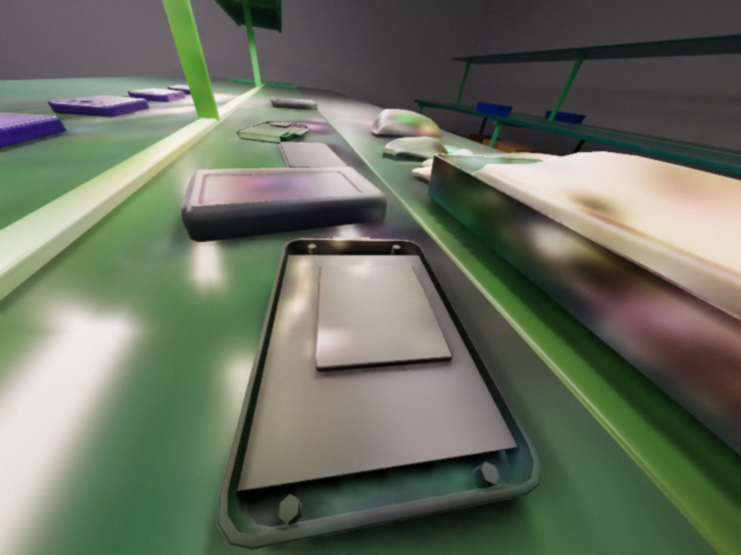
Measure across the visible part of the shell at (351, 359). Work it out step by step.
Physical size ≈ 17.8 cm
Opposite edges: (328, 238), (384, 523)
Size in the image = √((384 - 328)² + (523 - 238)²) = 290 px
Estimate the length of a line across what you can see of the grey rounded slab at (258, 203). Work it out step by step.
Physical size ≈ 19.2 cm
Opposite edges: (181, 206), (386, 200)
Size in the image = √((386 - 181)² + (206 - 200)²) = 205 px
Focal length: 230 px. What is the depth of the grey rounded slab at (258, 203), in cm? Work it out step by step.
Depth = focal length · physical size / size in the image = 230 · 19.2 / 205 = 21.5 cm
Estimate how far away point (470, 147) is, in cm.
73.3
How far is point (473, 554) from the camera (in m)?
0.084
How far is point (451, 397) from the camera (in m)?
0.112
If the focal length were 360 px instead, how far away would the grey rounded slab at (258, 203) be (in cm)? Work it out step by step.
Depth = focal length · physical size / size in the image = 360 · 19.2 / 205 = 33.7 cm
